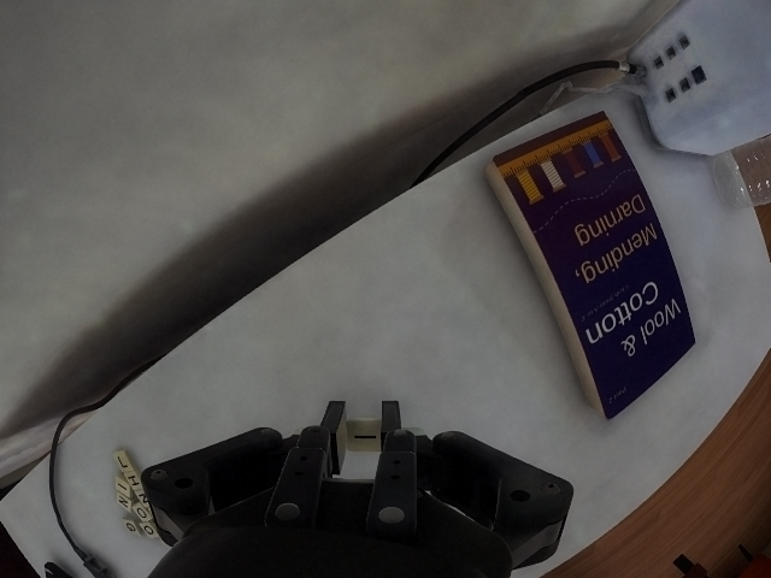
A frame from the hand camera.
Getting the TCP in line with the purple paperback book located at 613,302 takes 15.7 cm right and 5.9 cm up.
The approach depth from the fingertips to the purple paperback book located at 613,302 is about 1.7 cm.
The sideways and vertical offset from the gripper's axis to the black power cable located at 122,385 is 24.8 cm left and 3.0 cm down.
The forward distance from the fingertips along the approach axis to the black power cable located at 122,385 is 8.7 cm.
